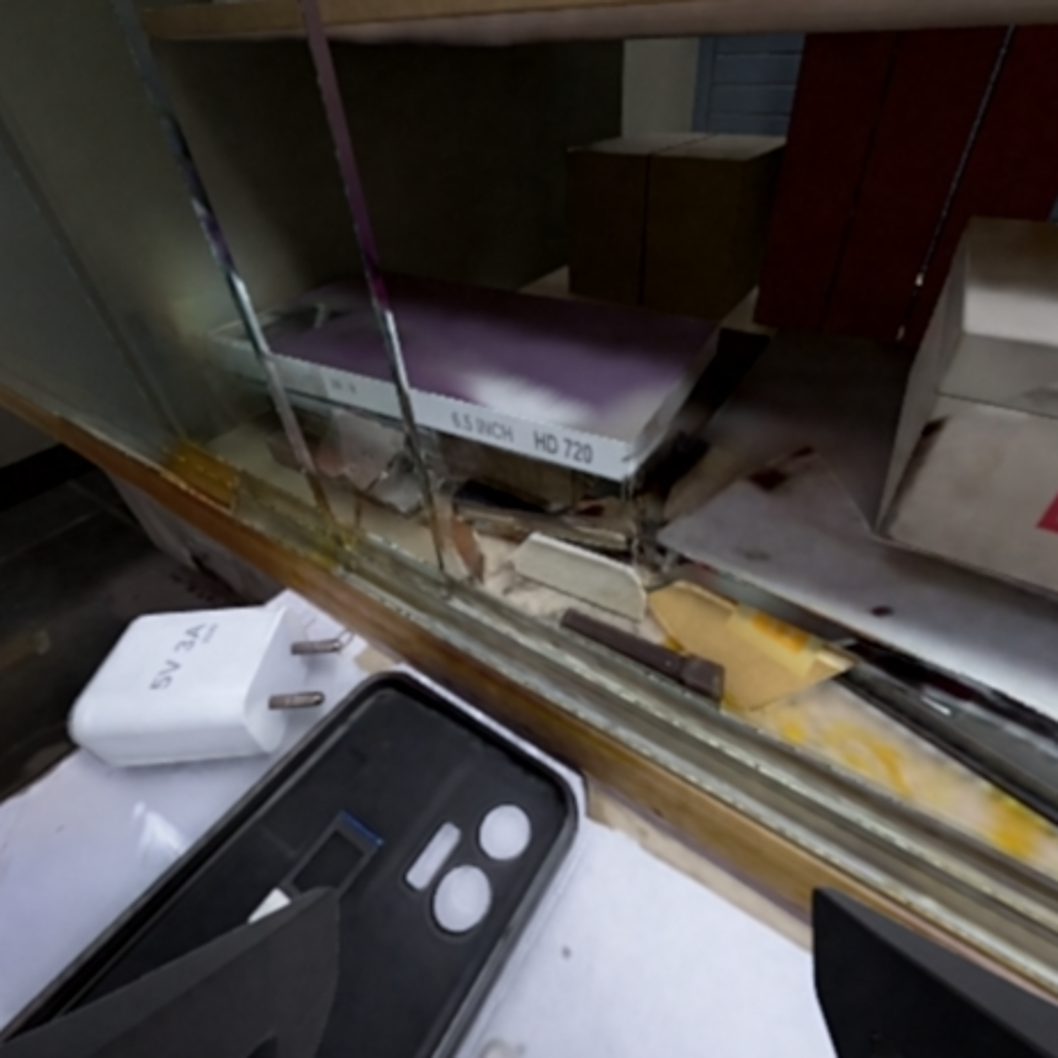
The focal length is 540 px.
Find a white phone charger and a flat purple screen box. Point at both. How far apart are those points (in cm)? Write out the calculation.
White phone charger: pixel (149, 704), depth ≈ 14.8 cm
Flat purple screen box: pixel (498, 390), depth ≈ 18.9 cm
Difference across the image ≈ 12.9 cm
Depth difference = 18.9 - 14.8 = 4.1 cm
Distance = sqrt(difference across the image^2 + depth difference^2) = sqrt(12.9^2 + 4.1^2) = 13.5 cm
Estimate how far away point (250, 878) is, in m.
0.138
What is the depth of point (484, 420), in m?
0.184
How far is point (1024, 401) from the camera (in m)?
0.112
